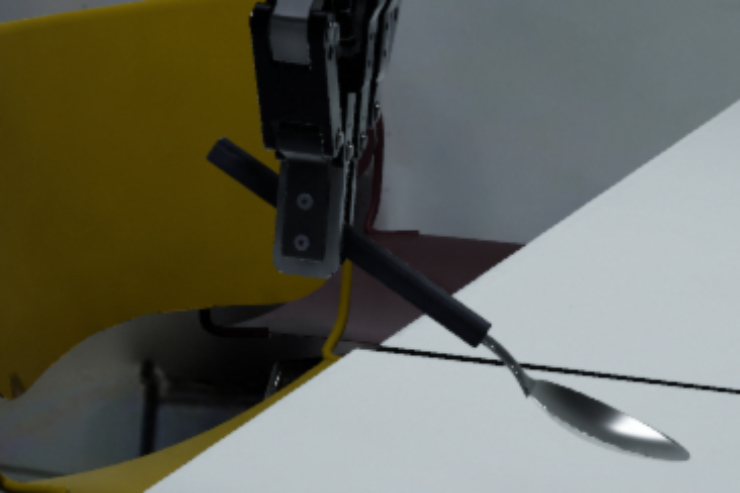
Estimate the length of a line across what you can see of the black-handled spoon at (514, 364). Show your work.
Physical size ≈ 12.9 cm
Edge pixels: (342, 249), (658, 460)
Size in the image = √((658 - 342)² + (460 - 249)²) = 380 px
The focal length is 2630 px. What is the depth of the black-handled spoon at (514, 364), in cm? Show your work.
Depth = focal length · physical size / size in the image = 2630 · 12.9 / 380 = 89.3 cm
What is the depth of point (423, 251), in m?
2.657
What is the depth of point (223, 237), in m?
2.140
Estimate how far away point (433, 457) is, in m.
1.060
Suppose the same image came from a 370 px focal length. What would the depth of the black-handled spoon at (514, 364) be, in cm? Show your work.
Depth = focal length · physical size / size in the image = 370 · 12.9 / 380 = 12.6 cm
